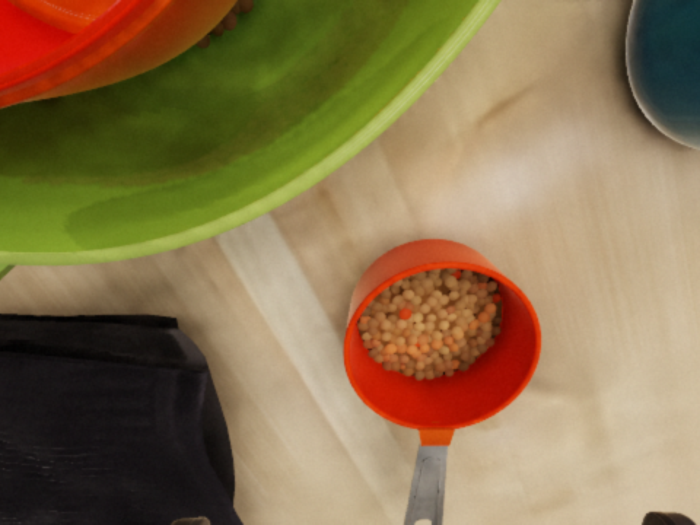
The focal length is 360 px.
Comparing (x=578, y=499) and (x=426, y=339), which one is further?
(x=578, y=499)

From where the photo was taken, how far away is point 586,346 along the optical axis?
16.6 centimetres

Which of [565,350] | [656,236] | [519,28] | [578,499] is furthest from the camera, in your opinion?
[578,499]

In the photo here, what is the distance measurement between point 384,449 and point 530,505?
9.7 cm

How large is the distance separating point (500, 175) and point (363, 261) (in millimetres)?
67

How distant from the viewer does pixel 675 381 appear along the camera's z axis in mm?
171

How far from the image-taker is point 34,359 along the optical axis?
14.3cm

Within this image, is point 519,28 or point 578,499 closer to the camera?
point 519,28

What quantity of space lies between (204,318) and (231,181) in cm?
9.8

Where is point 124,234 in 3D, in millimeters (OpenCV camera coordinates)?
(-42, -5, 70)

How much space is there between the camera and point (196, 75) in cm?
12.5

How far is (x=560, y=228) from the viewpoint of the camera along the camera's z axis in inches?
5.81

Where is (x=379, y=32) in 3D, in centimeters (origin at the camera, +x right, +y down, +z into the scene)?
(0.9, -6.4, 9.9)

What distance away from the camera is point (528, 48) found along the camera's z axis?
0.13 metres

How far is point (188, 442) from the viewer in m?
0.14

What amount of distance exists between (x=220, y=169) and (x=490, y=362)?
0.13 m

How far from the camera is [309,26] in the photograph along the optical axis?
117mm
